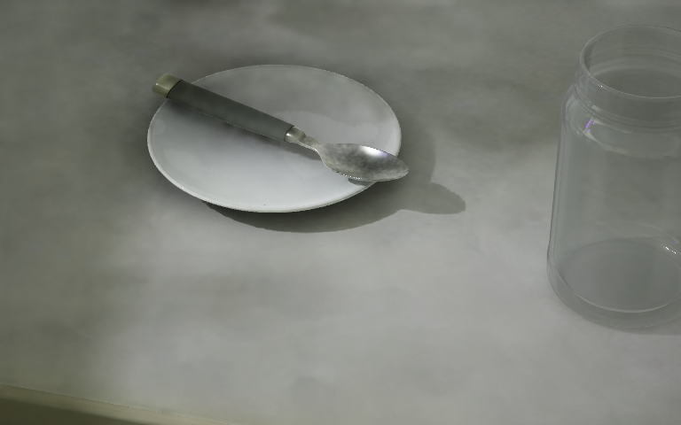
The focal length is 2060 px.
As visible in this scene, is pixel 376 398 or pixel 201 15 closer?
pixel 376 398

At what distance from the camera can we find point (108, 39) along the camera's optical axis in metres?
1.239

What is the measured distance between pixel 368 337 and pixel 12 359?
17.5 centimetres

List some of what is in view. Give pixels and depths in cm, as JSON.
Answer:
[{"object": "spoon", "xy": [379, 164], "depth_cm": 110.9}]

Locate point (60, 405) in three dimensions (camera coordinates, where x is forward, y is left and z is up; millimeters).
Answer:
(980, 133, -92)

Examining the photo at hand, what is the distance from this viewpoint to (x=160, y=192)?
1115 mm

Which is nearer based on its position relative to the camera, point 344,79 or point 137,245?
point 137,245

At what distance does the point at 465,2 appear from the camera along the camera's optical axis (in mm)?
1277

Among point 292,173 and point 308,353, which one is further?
point 292,173

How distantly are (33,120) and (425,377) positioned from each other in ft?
1.004

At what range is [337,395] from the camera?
0.986 metres

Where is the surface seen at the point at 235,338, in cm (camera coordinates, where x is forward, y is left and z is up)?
(101.9, 5.2, -6.3)

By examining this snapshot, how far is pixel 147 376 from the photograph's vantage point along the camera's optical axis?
3.266 ft

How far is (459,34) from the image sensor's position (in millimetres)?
1247

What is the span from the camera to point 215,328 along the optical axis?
1.025 meters

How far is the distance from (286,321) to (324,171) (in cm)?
12.1

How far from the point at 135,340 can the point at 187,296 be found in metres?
0.042

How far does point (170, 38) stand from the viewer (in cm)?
124.0
